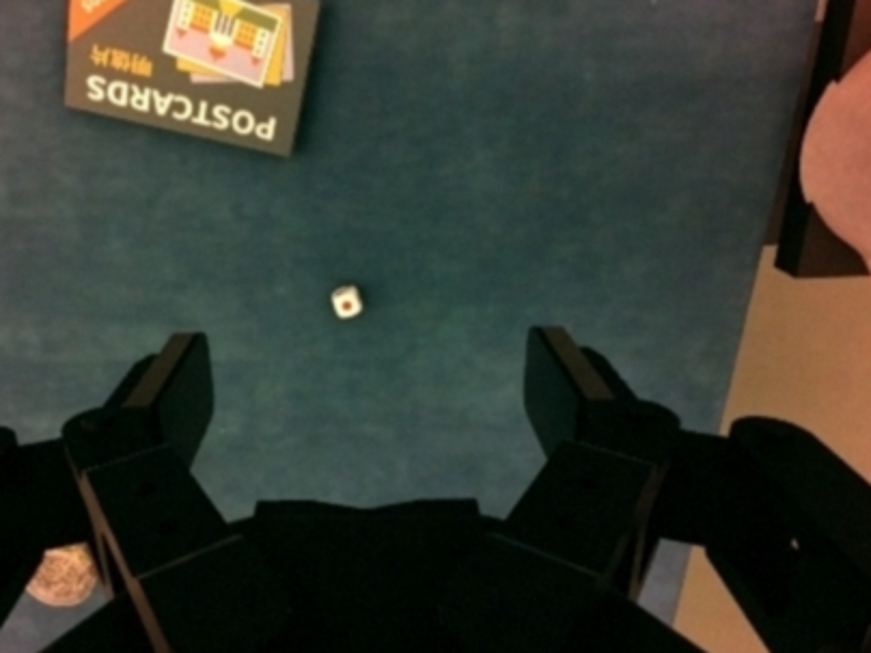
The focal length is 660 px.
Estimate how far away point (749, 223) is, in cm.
44.4
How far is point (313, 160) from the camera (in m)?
0.439
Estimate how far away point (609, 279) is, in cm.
46.3
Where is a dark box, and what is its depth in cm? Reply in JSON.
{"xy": [205, 44], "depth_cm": 39.8}
